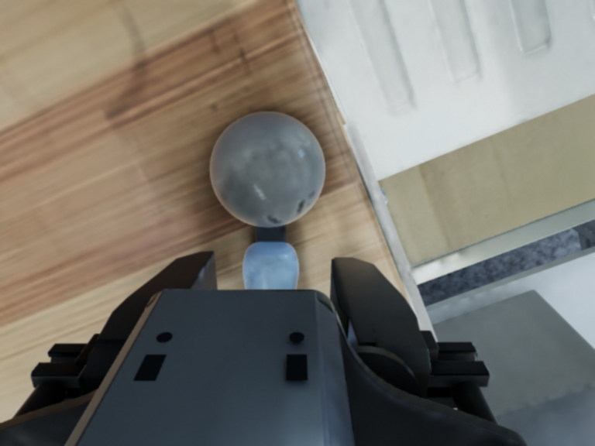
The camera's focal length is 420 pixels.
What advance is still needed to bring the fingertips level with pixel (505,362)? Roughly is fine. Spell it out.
Twenty-five centimetres
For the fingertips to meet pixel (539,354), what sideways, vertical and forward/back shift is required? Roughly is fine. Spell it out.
Twenty-seven centimetres right, twenty-three centimetres down and twenty-five centimetres forward
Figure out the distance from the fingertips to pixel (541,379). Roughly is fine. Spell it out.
Forty-one centimetres
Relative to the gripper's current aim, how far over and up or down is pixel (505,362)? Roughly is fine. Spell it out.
Twenty-four centimetres right and twenty-five centimetres down
